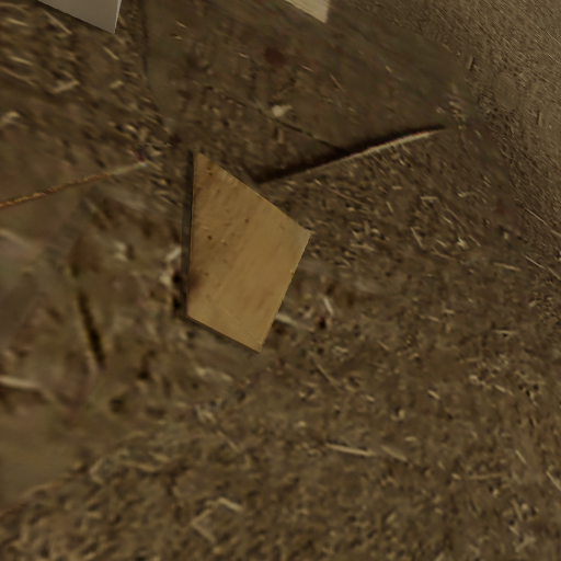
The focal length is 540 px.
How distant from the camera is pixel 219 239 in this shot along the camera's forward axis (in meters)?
0.25

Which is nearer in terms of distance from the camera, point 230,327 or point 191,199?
point 230,327

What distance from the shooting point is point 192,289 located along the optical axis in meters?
0.23

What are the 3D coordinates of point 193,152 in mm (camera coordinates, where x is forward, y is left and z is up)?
(266, 43, 63)

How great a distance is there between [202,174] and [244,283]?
2.32 inches

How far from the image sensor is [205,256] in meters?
0.24

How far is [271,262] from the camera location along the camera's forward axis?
25.8cm

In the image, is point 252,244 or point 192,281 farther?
point 252,244

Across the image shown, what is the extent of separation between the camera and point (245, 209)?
0.27 metres

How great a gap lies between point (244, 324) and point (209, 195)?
0.218 ft

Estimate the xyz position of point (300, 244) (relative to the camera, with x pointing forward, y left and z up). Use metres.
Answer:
(0.273, -0.010, 0.018)

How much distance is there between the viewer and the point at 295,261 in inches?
10.49

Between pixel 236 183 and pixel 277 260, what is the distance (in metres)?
0.04

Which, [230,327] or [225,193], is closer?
[230,327]

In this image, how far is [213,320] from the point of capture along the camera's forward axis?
0.23 meters

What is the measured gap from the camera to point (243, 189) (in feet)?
0.89

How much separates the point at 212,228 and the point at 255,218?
0.03 m
